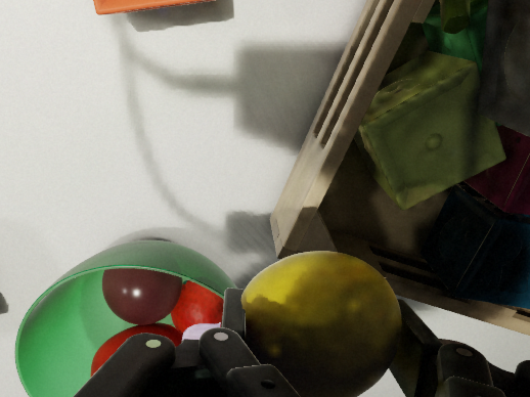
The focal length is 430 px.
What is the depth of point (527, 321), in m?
0.272
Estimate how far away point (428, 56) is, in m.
0.231
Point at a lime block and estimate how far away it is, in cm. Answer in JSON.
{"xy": [446, 135], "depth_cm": 21.2}
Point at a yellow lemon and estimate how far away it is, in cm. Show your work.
Pixel: (317, 348)
Edges: (264, 269), (383, 374)
Span in the image = sqrt((383 - 264)^2 + (374 - 269)^2) = 159 px
Actual span: about 5.1 cm
Distance = focal length * actual span / span in the image = 430 * 5.1 / 159 = 13.8 cm
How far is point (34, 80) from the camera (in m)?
0.254
